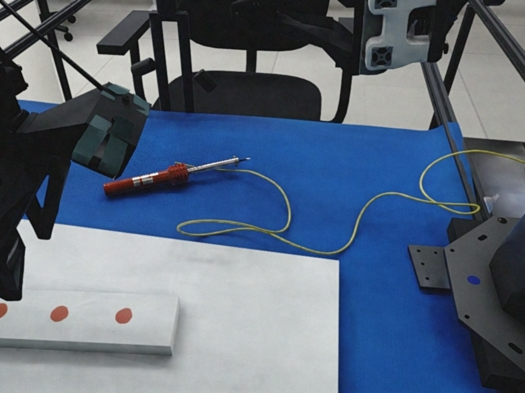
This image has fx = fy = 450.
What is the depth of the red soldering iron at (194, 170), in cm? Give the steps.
Actual size ≈ 20.0 cm
Opposite edges: (103, 189), (249, 159)
Apparent size = √((249 - 103)² + (189 - 159)²) = 149 px
Distance = focal length × actual size / apparent size = 450 × 20.0 / 149 = 60.4 cm
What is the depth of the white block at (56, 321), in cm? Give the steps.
Actual size ≈ 5.7 cm
Opposite edges: (55, 350), (58, 290)
Apparent size = √((58 - 55)² + (350 - 290)²) = 60 px
Distance = focal length × actual size / apparent size = 450 × 5.7 / 60 = 42.8 cm
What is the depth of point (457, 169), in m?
0.590
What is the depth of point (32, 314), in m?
0.420
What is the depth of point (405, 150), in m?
0.650
